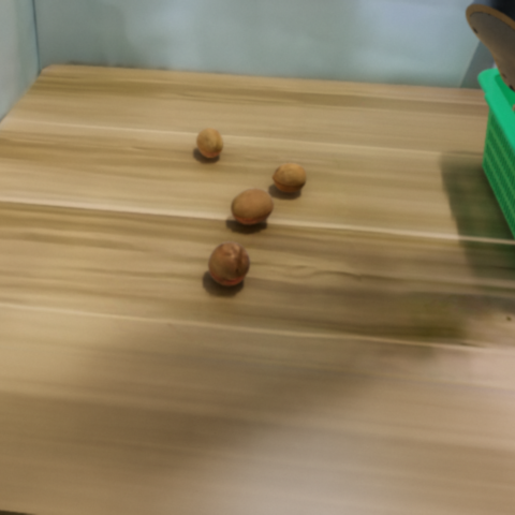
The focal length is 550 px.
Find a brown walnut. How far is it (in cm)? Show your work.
Pixel: (294, 173)
Endpoints: (272, 177), (306, 177)
Size in the image = 306 - 272 = 34 px
Physical size ~ 3.5 cm
Distance = focal length * physical size / size in the image = 550 * 3.5 / 34 = 56.6 cm
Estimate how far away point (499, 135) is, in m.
0.559
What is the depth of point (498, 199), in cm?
57.4
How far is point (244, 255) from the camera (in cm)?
47.4
